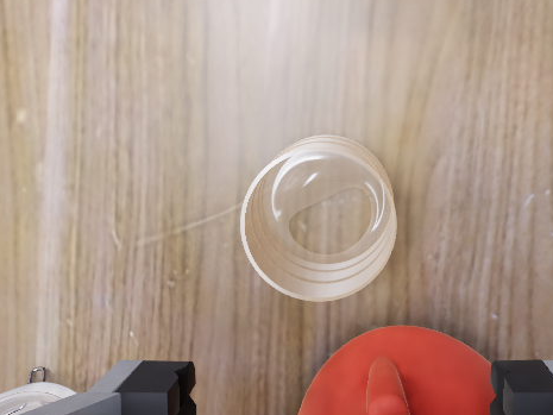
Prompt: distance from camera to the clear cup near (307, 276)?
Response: Depth: 26.4 cm.

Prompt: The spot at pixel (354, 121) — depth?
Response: That's 28.6 cm.

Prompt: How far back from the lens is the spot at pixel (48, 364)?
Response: Looks like 32.7 cm.

